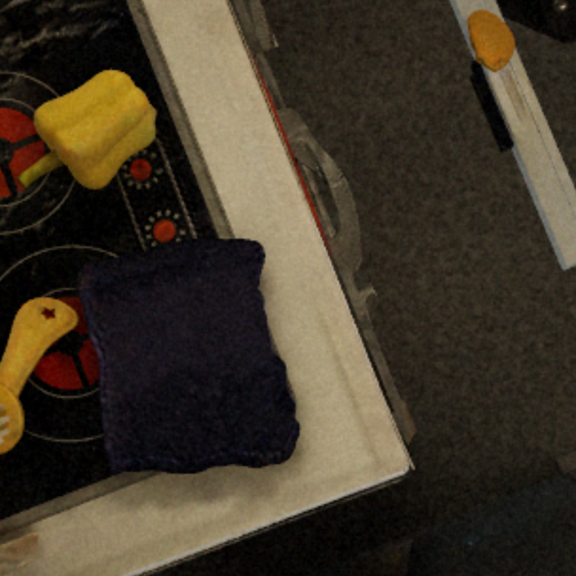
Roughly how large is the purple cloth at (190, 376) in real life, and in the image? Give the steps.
Real span ≈ 12.2 cm
Endpoints: (166, 242), (208, 469)
Span in the image = sqrt((208 - 166)^2 + (469 - 242)^2) = 231 px
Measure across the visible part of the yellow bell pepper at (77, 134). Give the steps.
Real span ≈ 4.9 cm
Endpoints: (48, 102), (114, 174)
Span in the image = sqrt((114 - 48)^2 + (174 - 102)^2) = 98 px
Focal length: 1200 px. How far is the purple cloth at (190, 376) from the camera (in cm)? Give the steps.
Depth = focal length * real span / span in the image = 1200 * 12.2 / 231 = 63.4 cm
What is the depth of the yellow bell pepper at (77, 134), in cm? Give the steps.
Depth = focal length * real span / span in the image = 1200 * 4.9 / 98 = 60.0 cm
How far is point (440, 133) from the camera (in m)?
1.349
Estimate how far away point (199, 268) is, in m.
0.632
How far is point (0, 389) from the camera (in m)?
0.637
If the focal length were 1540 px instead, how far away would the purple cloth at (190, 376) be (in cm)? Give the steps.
Depth = focal length * real span / span in the image = 1540 * 12.2 / 231 = 81.3 cm
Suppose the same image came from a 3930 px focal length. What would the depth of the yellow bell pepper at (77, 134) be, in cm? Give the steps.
Depth = focal length * real span / span in the image = 3930 * 4.9 / 98 = 196.5 cm
